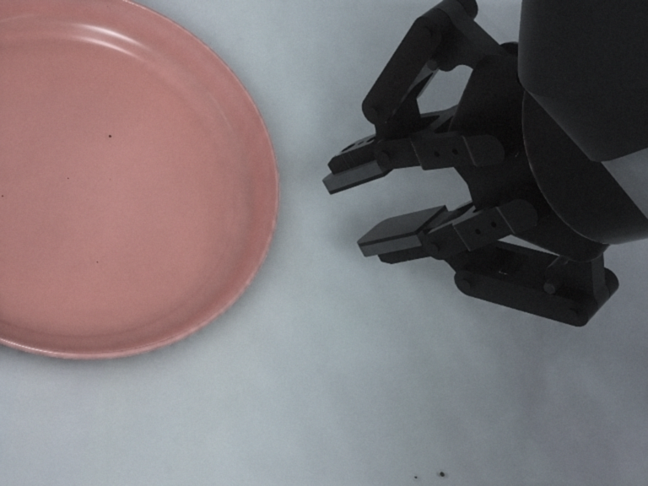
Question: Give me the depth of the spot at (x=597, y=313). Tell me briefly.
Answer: 28.5in or so.

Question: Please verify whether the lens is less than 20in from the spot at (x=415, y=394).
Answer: nope

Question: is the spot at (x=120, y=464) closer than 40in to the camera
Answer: yep

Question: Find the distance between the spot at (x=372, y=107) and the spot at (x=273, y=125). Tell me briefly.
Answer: Roughly 8.0in in a straight line.

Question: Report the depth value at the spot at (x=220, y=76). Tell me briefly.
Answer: Estimated at 27.0in.

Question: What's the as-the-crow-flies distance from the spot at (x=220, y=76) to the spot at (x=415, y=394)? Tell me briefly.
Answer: Close to 7.4in.

